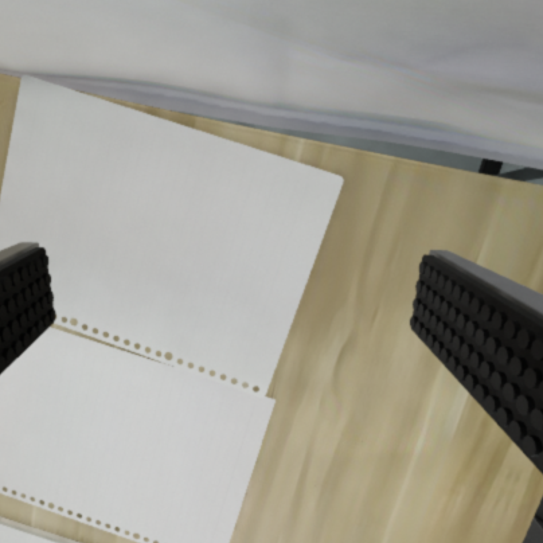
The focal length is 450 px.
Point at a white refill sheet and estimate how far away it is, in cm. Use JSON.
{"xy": [82, 190], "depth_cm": 35.6}
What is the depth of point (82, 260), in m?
0.369
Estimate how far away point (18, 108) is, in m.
0.350
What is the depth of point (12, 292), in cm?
9.8
